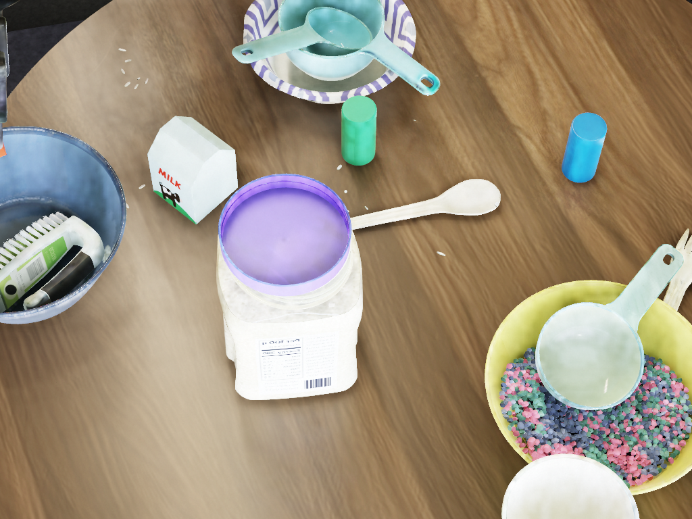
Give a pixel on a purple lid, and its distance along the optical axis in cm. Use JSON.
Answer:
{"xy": [291, 210], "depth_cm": 107.4}

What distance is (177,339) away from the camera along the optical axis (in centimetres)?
119.3

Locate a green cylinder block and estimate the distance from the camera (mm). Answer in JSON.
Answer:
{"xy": [363, 108], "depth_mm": 1240}

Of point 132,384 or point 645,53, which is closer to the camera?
point 132,384

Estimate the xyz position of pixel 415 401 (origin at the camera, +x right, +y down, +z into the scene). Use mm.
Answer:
(54, 109, 1168)

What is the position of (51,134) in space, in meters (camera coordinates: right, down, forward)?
(-0.237, -0.100, 1.217)

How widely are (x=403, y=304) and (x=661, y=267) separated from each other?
8.11 inches

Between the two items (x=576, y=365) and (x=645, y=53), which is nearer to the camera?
(x=576, y=365)

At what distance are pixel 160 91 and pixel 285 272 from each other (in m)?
0.339

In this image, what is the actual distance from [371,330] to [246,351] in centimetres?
14.3

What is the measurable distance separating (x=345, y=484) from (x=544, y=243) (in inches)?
10.66

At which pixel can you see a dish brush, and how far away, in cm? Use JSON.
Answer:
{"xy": [53, 242], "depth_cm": 120.0}

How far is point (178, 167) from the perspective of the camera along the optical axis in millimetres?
1207

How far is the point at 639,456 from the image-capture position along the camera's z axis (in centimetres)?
111.3

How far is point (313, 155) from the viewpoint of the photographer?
1289mm

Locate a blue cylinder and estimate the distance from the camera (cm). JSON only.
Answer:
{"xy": [582, 168], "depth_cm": 126.0}

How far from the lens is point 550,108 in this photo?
132.0 centimetres

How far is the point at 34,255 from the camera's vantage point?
1.187m

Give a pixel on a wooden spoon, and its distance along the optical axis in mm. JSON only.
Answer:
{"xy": [454, 197], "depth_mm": 1265}

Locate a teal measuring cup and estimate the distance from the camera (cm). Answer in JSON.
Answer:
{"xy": [319, 37], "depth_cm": 128.5}

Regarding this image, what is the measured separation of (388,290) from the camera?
1.219 m

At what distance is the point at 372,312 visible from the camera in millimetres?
1209

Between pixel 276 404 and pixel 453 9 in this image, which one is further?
pixel 453 9
